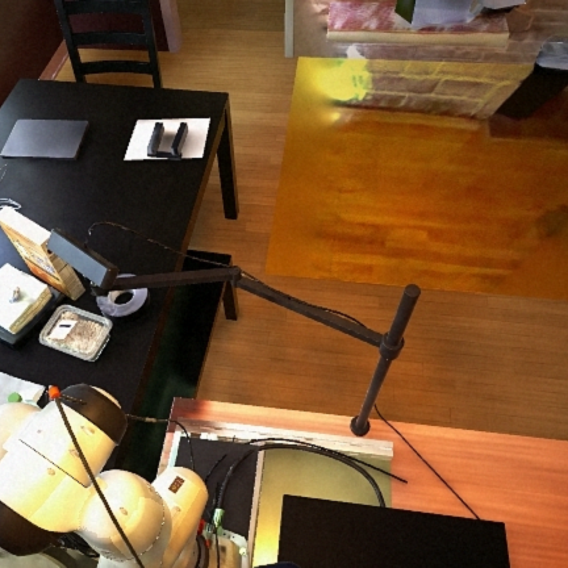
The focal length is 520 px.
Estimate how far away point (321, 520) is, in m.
1.163
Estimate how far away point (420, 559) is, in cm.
111.1
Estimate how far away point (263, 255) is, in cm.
262.9
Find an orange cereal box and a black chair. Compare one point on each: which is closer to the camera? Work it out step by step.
Orange cereal box: pixel (25, 241), depth ≈ 147.3 cm
Black chair: pixel (146, 37), depth ≈ 227.7 cm
Compare the depths: 147.3 < 227.7
Closer to the camera: orange cereal box
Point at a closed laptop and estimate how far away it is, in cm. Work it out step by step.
Location: (42, 143)
Edges: (7, 140), (83, 140)
Size in pixels = 83 - 7 = 76 px
Real size ≈ 30.6 cm
Distance = focal length · real size / size in pixels = 520 · 30.6 / 76 = 209.4 cm
